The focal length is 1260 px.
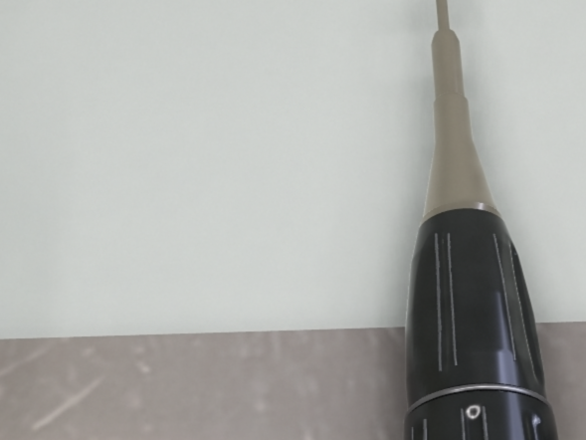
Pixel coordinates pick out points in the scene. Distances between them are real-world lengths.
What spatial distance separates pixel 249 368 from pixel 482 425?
52mm

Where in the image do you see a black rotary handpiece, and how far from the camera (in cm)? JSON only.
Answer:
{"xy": [468, 419], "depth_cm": 20.0}

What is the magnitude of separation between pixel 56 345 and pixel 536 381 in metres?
0.090

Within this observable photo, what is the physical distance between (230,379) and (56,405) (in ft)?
0.106

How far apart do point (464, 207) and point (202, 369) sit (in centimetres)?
5.7

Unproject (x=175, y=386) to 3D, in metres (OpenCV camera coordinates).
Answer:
(-0.022, 0.031, 0.232)

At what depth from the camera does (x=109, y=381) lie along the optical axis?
0.233m

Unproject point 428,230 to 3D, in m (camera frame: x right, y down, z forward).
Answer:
(0.024, 0.002, 0.228)

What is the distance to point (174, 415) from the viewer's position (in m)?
0.229

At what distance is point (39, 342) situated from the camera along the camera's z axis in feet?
0.782

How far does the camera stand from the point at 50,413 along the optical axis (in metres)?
0.230

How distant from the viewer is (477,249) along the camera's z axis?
221mm

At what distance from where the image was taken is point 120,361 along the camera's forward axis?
0.773 feet

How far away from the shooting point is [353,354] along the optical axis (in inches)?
9.25

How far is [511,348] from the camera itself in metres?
0.209
